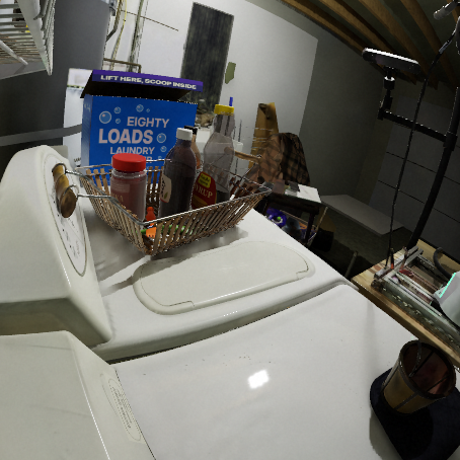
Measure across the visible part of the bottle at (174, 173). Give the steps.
Actual size ~ 6.4 cm
Edge pixels: (162, 171), (195, 177)
Size in pixels = sqrt((195 - 162)**2 + (177 - 171)**2) = 34 px
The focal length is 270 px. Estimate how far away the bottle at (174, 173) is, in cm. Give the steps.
Distance = focal length * actual size / size in pixels = 270 * 6.4 / 34 = 50.8 cm
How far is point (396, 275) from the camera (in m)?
0.598
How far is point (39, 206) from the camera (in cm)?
26.5
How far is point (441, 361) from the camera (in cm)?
20.6
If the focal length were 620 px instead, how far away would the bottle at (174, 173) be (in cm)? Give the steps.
Distance = focal length * actual size / size in pixels = 620 * 6.4 / 34 = 116.7 cm
